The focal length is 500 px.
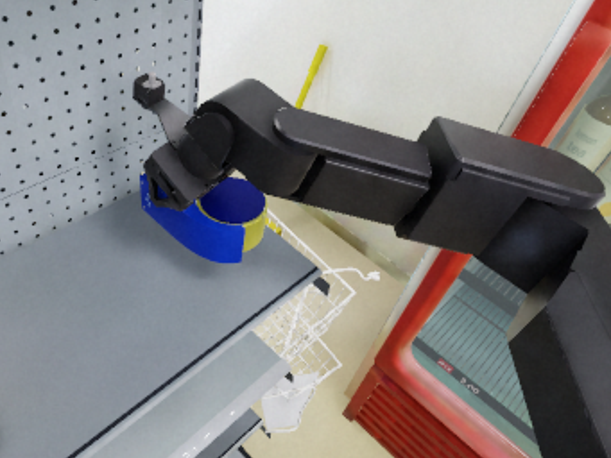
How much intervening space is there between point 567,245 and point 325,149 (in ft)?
0.776

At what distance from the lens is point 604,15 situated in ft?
2.347

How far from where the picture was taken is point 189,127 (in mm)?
467

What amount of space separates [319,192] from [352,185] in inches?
1.19

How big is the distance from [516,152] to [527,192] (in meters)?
0.048

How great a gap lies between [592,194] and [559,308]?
0.489 ft

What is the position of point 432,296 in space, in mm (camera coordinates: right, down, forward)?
(266, 145, 1144)

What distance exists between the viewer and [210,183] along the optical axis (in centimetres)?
53.3

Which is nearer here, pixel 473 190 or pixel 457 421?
pixel 473 190

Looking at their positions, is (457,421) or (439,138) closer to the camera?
(439,138)

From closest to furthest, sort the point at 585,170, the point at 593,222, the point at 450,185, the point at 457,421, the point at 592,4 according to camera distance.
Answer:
1. the point at 450,185
2. the point at 593,222
3. the point at 585,170
4. the point at 592,4
5. the point at 457,421

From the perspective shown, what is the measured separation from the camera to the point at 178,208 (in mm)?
534

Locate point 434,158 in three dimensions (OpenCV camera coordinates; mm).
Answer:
(114, -65, 485)

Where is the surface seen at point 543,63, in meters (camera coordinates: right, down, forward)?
(0.357, -0.255, 0.833)

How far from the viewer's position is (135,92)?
1.704 ft

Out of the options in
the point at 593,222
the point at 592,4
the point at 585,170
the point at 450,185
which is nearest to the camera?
the point at 450,185

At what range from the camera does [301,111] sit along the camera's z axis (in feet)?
1.491

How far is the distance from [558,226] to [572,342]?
15.2cm

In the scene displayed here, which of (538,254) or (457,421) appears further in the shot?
(457,421)

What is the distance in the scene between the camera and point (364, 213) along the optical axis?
1.639 ft

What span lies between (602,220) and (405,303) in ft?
2.542

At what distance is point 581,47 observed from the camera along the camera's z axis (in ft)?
2.402

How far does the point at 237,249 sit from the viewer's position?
1.929ft
